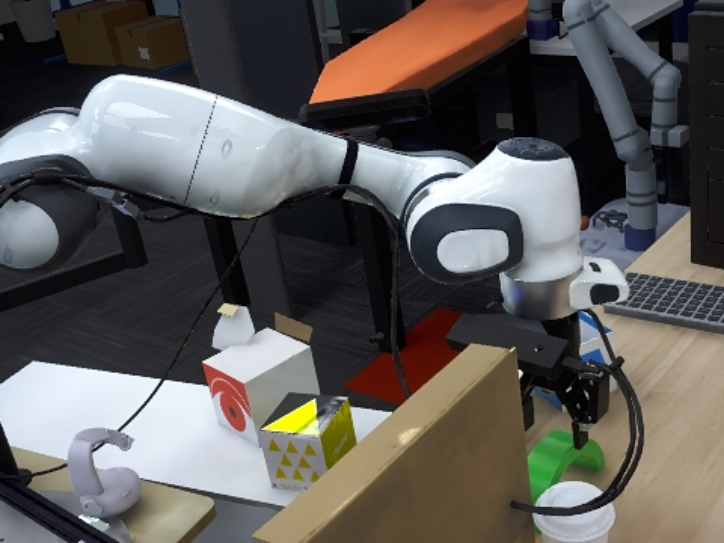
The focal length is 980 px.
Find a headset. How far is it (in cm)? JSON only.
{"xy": [98, 501], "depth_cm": 133.6}
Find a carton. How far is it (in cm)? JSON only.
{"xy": [234, 388], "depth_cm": 175.1}
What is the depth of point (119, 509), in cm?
134.5
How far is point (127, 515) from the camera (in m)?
1.38
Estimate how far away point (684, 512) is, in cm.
110.9
